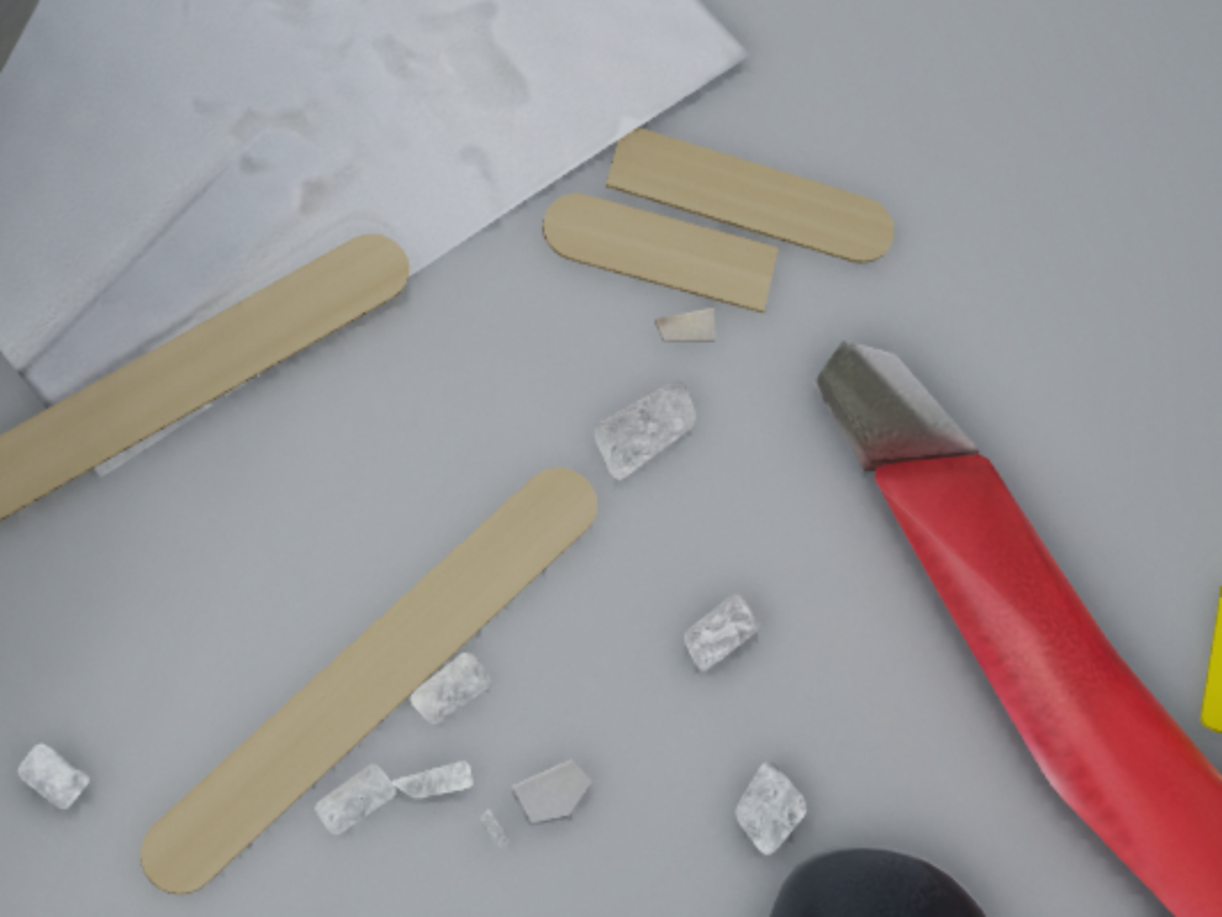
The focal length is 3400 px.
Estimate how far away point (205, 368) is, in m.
0.86
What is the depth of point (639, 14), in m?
0.91
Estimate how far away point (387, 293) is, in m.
0.87
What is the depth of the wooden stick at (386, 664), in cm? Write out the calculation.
Real size ≈ 15.1 cm
Endpoints: (149, 882), (587, 481)
Size in pixels = √((587 - 149)² + (882 - 481)²) = 594 px
Distance = focal length · real size / size in pixels = 3400 · 15.1 / 594 = 86.4 cm
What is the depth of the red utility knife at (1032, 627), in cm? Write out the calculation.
Real size ≈ 3.1 cm
Endpoints: (981, 666), (1077, 595)
Size in pixels = √((1077 - 981)² + (666 - 595)²) = 119 px
Distance = focal length · real size / size in pixels = 3400 · 3.1 / 119 = 88.6 cm
